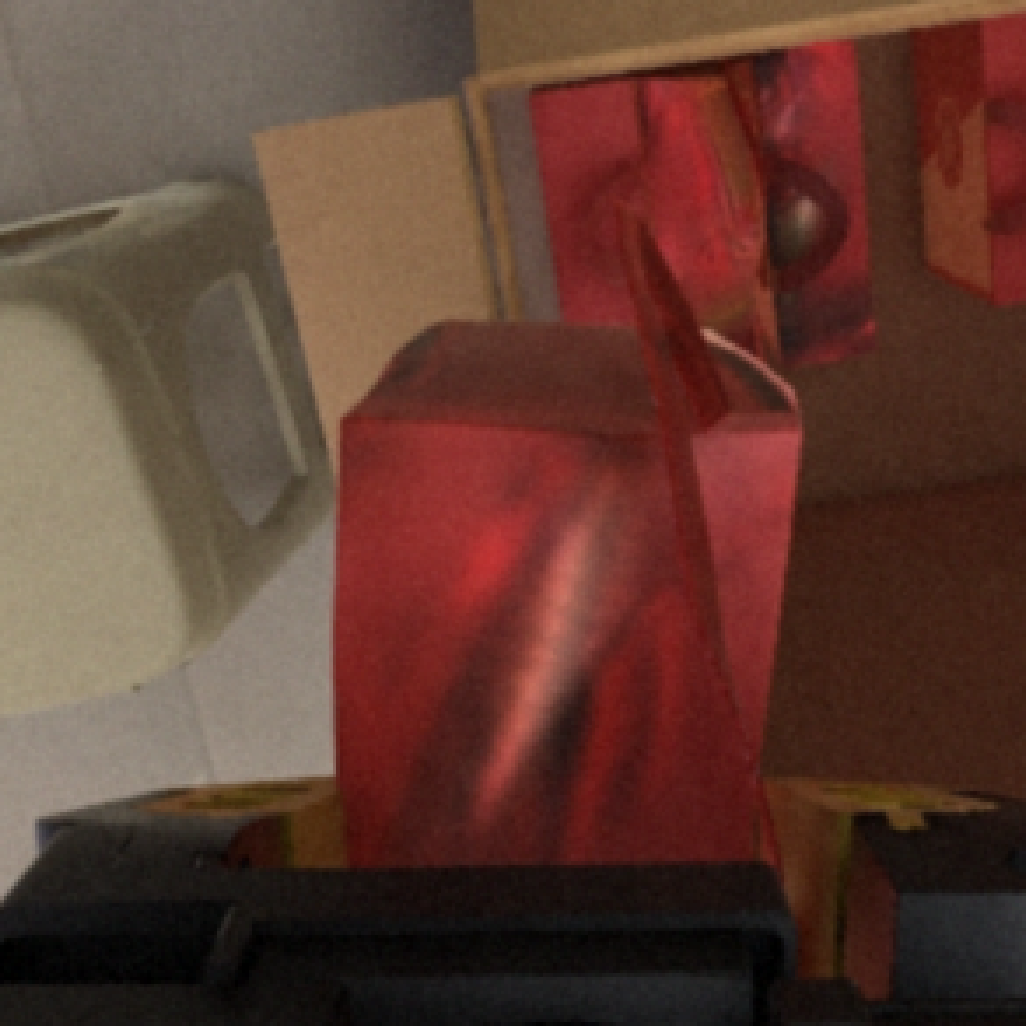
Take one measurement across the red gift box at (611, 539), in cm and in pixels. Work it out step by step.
True size ≈ 5.8 cm
Edge pixels: (336, 528), (787, 546)
Size in pixels = sqrt((787 - 336)^2 + (546 - 528)^2) = 451 px
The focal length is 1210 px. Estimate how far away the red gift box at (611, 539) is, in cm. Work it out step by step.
Distance from the camera = focal length * true size / size in pixels = 1210 * 5.8 / 451 = 15.6 cm
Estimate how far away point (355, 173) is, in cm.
37.0
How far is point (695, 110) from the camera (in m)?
0.673
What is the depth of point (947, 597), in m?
0.713
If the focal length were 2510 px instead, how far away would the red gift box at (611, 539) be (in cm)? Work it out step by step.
Distance from the camera = focal length * true size / size in pixels = 2510 * 5.8 / 451 = 32.3 cm
